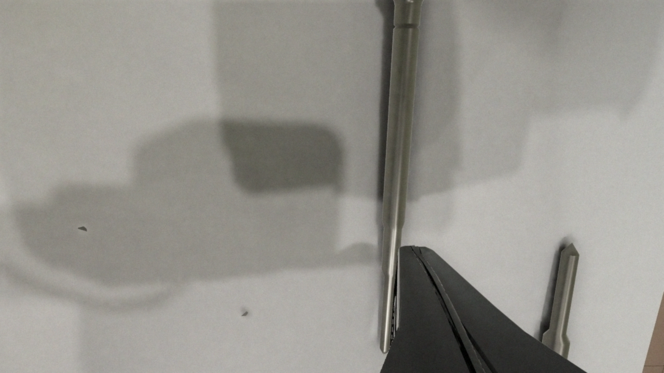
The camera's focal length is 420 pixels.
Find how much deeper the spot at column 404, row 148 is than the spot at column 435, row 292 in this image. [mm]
34 mm
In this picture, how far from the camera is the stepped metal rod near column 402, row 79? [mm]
97 mm
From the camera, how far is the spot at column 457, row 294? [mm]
68 mm
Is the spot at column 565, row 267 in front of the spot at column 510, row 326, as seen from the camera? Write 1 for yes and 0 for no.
0
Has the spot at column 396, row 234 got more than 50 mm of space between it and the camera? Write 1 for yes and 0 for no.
1
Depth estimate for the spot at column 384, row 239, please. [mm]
110 mm
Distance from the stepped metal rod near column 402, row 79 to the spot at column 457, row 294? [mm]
52 mm
